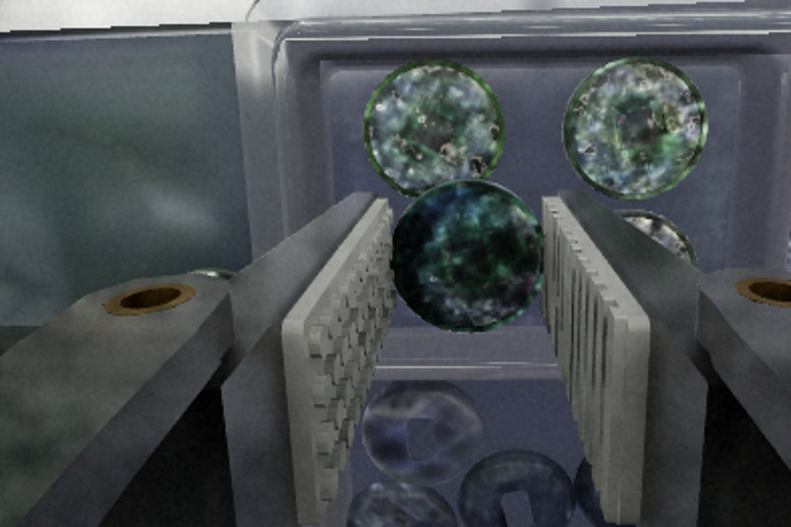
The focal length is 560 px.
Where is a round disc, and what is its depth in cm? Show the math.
Location: (385, 437)
Edge pixels: (362, 433), (483, 433)
Apparent span = 483 − 362 = 121 px
Real span ≈ 2.8 cm
Distance from the camera = focal length × real span / apparent span = 560 × 2.8 / 121 = 13.0 cm
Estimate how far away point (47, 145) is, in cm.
12.1
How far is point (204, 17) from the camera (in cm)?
11.4
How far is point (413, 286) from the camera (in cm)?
10.2
